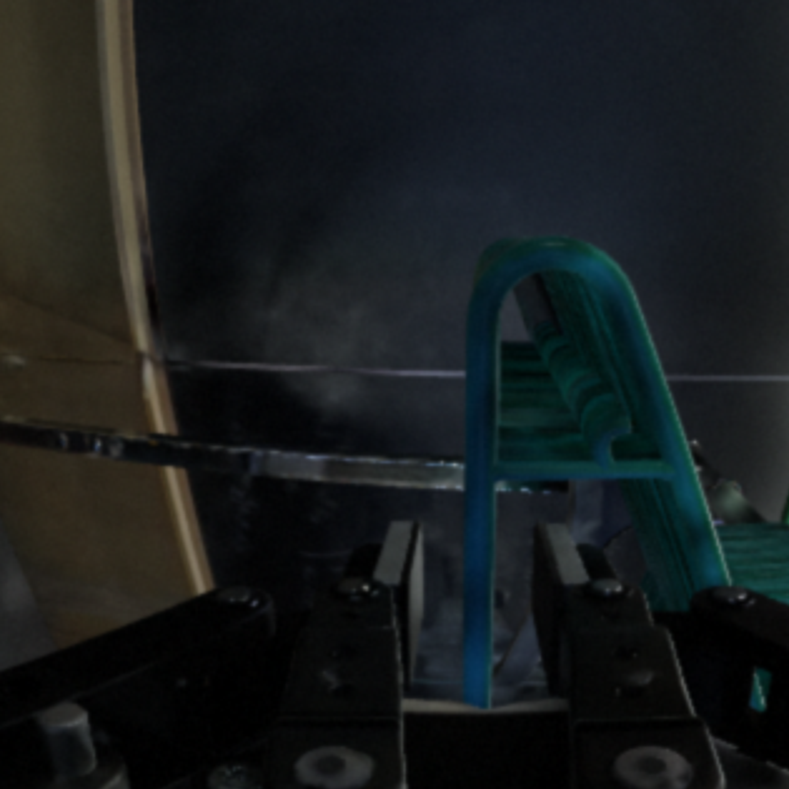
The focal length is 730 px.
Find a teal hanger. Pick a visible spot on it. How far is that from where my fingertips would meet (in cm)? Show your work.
Where the fingertips would meet: at (475, 564), depth ≈ 15.1 cm
Teal hanger: at (652, 384), depth ≈ 19.0 cm
Ahead = object depth - fingertip depth = 19.0 - 15.1 = 3.9 cm
Right of the fingertips ≈ 4.8 cm
Down from the fingertips ≈ -3.5 cm
Distance = sqrt(ahead^2 + right^2 + down^2) = sqrt(3.9^2 + 4.8^2 + (-3.5)^2) = 7.1 cm
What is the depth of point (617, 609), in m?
0.10
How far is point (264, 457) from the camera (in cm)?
62.4
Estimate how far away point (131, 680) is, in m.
0.07
